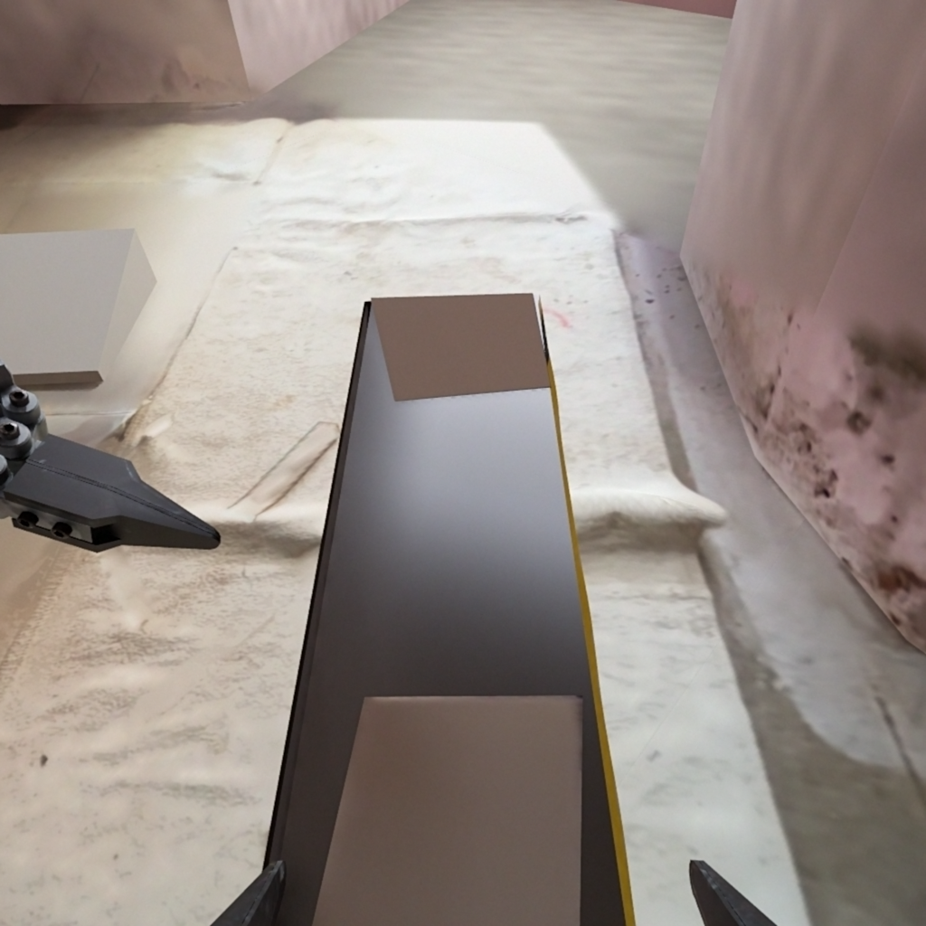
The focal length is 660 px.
In the tool frame, what is the left/right and up/down move toward the spot at (354, 730), in inches? Answer: 1.4 in to the left, 0.7 in up
Distance between end-effector fingertips and the spot at (550, 778), in inches? Answer: 0.9 in
Which horizontal and vertical shift centers the end effector on the spot at (93, 541), in inches? Answer: 4.8 in to the left, 2.6 in up
The spot at (93, 541) — how far ahead of the fingertips along the approach axis, in inches? Answer: 1.9 in
